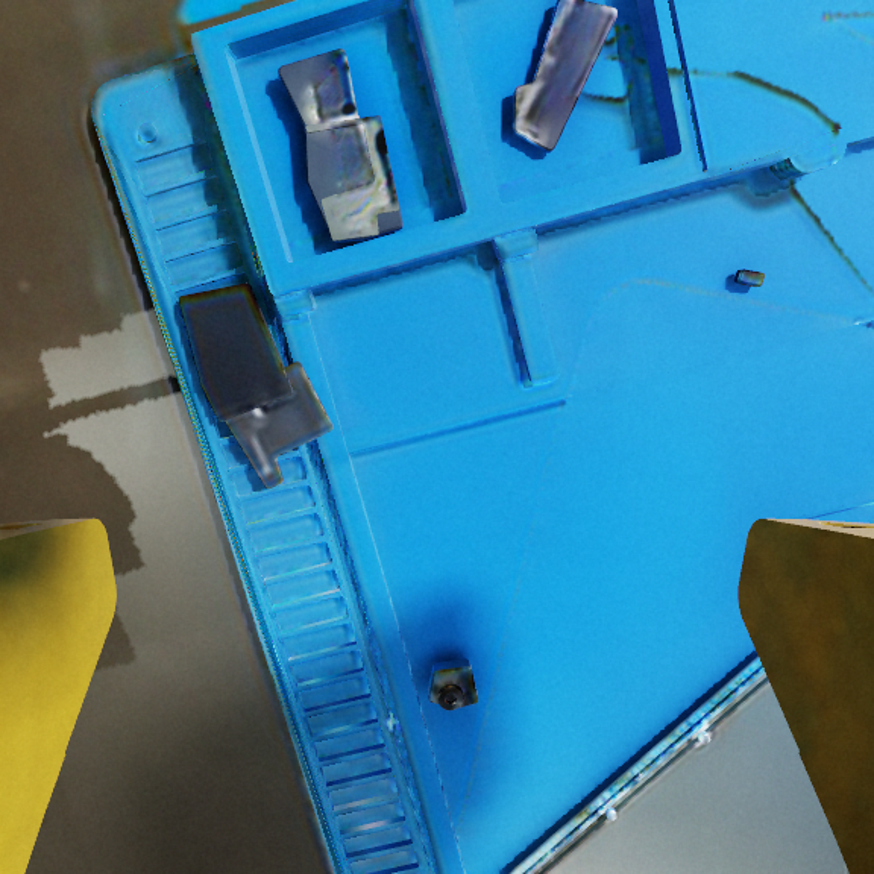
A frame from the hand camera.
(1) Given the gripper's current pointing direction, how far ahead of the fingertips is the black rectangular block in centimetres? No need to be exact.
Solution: 5 cm
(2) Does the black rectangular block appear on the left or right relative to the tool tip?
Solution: Left
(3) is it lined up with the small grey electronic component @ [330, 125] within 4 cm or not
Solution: No
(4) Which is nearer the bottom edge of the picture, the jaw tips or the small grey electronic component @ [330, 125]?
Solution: The jaw tips
